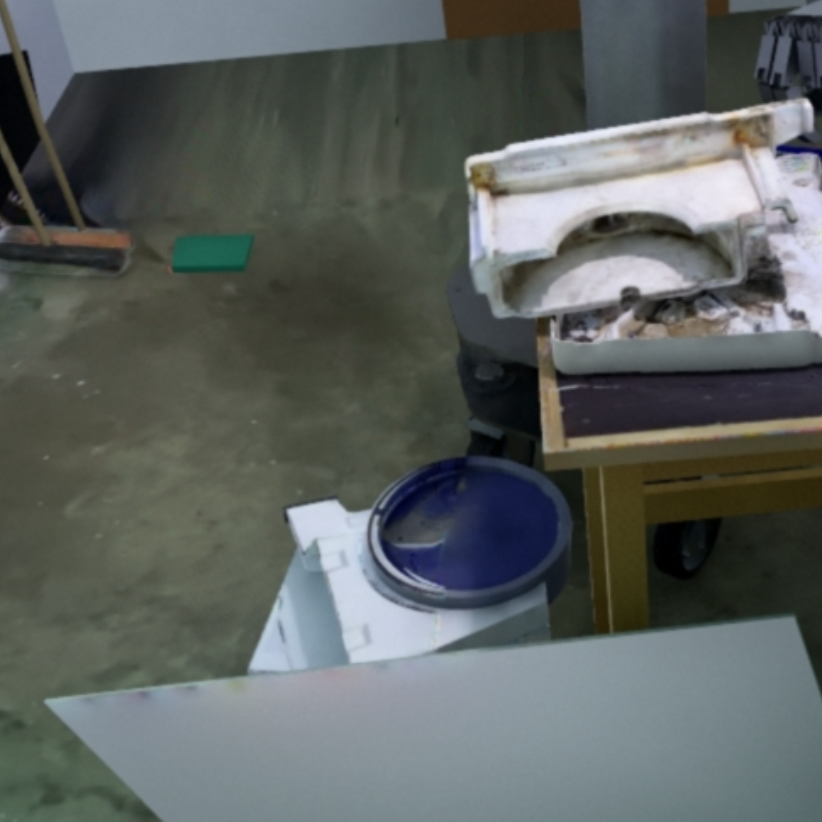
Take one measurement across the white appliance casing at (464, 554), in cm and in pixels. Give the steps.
Actual span ≈ 30.0 cm
Edge pixels: (329, 589), (571, 527)
Span in the image = sqrt((571 - 329)^2 + (589 - 527)^2) = 250 px
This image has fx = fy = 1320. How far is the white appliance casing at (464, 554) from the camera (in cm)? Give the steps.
Distance from the camera = focal length * actual span / span in the image = 1320 * 30.0 / 250 = 158.4 cm
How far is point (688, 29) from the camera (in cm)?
191.8
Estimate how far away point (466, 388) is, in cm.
218.5
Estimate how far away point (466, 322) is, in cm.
207.8
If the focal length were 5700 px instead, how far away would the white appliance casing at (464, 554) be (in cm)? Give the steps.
Distance from the camera = focal length * actual span / span in the image = 5700 * 30.0 / 250 = 684.0 cm
